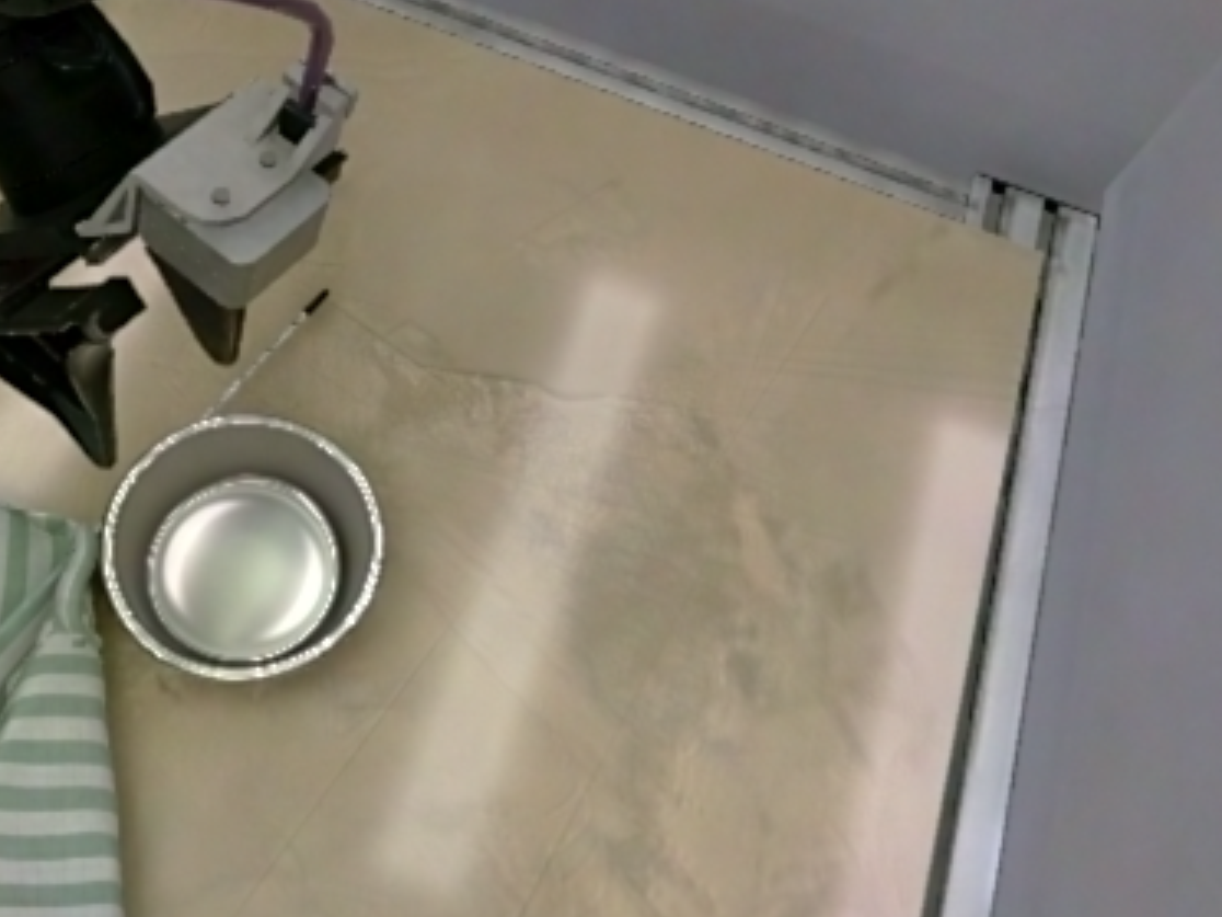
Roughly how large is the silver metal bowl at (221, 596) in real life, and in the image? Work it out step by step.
Actual size ≈ 11.8 cm
Edge pixels: (98, 548), (386, 548)
Size in the image = 386 - 98 = 288 px
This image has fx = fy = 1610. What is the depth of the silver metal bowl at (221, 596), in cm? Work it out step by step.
Depth = focal length · actual size / size in the image = 1610 · 11.8 / 288 = 66.0 cm
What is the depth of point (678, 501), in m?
0.74
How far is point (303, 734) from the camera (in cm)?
66.6
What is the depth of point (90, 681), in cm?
63.9
